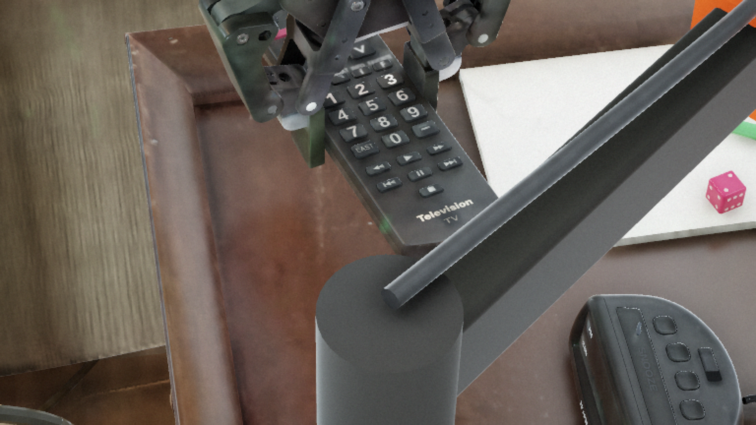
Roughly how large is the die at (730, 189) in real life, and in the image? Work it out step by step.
True size ≈ 2.0 cm
Opposite edges: (707, 199), (744, 184)
Size in pixels = √((744 - 707)² + (199 - 184)²) = 40 px
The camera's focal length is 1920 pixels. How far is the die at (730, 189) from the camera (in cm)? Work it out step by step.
Depth = focal length × true size / size in pixels = 1920 × 2.0 / 40 = 96.0 cm
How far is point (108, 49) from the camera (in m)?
1.335
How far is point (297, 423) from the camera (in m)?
0.860
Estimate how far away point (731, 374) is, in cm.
83.5
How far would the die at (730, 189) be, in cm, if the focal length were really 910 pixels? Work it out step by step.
Depth = focal length × true size / size in pixels = 910 × 2.0 / 40 = 45.5 cm
